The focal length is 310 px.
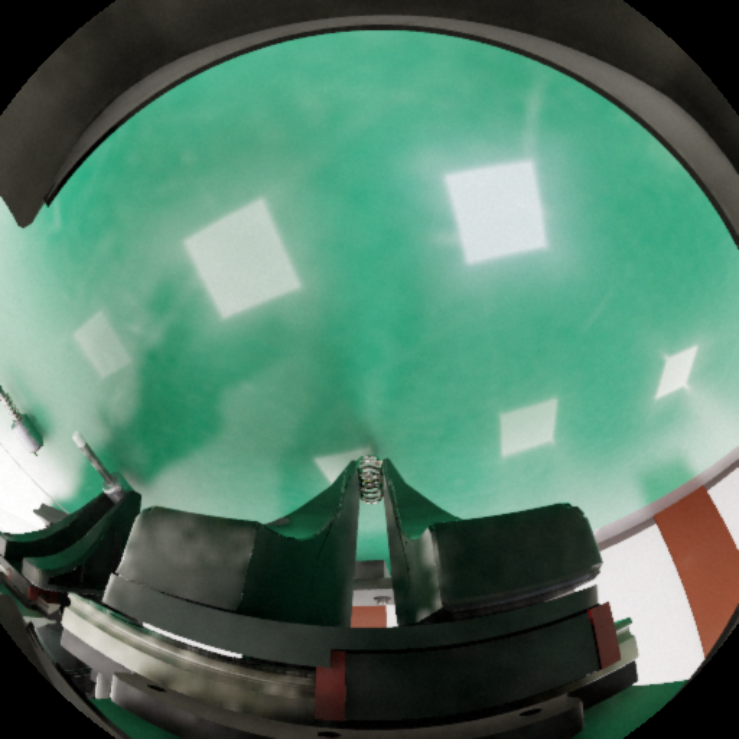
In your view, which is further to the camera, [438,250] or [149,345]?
[149,345]

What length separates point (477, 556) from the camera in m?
0.026

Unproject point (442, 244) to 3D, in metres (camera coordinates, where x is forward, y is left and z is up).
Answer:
(0.095, -0.024, 0.041)

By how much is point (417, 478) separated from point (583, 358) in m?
0.108

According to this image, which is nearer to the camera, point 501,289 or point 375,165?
point 375,165

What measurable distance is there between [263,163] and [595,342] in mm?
150

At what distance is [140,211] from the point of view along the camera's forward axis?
8.3 centimetres

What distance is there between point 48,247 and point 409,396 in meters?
0.196

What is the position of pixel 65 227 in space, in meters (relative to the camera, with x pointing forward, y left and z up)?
(0.081, 0.139, 0.065)

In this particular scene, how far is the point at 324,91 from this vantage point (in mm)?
66

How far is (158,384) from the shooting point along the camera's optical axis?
130mm

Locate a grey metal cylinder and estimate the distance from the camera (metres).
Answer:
[121,488], 0.166 metres

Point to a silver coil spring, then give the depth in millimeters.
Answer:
(378, 464), 137 millimeters

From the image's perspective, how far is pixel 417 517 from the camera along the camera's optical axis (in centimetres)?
7.0

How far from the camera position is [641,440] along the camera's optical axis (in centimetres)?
15.6

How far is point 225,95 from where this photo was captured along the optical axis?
6.4 cm

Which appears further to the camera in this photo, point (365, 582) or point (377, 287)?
point (365, 582)

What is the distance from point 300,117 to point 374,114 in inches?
0.89

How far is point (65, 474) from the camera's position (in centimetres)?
20.6
